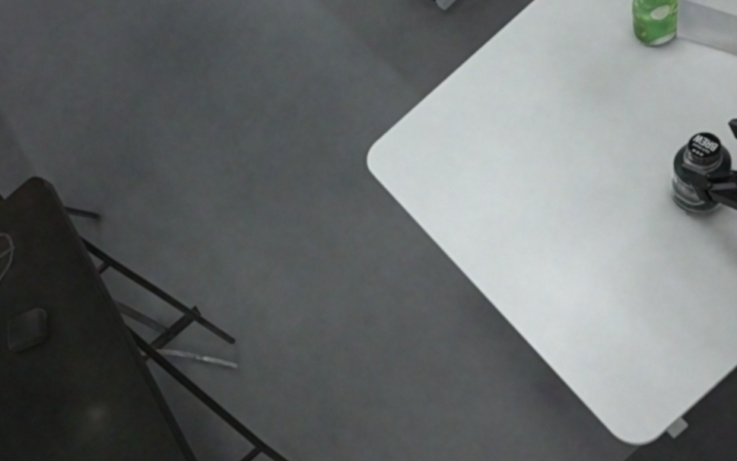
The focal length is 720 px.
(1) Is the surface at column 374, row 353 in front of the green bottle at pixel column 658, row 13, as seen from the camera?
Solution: no
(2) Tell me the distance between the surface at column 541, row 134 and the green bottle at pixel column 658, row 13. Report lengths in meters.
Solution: 0.23m
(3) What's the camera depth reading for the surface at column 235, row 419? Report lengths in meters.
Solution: 1.56m
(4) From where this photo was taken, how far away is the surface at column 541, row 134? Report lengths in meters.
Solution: 1.05m
